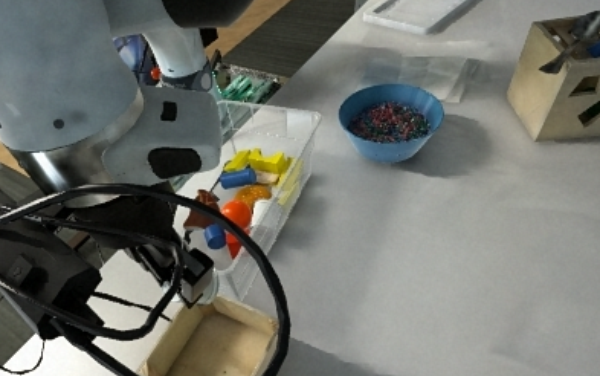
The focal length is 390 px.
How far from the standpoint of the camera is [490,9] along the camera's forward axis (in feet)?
3.546

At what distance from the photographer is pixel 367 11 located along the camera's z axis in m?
1.116

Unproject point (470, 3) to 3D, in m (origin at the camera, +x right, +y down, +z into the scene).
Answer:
(0.431, -0.468, 1.117)

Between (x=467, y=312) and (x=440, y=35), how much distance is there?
734 mm

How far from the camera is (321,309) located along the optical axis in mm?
528

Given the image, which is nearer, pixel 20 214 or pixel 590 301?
pixel 20 214

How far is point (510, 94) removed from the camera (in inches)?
31.63

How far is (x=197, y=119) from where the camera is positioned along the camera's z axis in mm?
250

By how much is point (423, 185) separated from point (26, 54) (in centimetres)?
60.0

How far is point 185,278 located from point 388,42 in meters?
0.896

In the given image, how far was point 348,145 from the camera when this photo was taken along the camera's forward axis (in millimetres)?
764

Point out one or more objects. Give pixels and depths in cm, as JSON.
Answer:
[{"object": "wooden shape sorter cube", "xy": [544, 106], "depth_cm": 69.4}, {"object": "metal spoon", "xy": [585, 23], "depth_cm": 70.6}, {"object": "blue bowl", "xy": [393, 90], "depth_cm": 77.6}]

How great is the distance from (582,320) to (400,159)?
1.127 feet

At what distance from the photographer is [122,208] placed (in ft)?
0.832

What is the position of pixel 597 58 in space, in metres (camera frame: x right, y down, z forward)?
(0.420, -0.179, 0.628)

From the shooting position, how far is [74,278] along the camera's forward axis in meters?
0.195

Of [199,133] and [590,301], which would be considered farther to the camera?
[590,301]
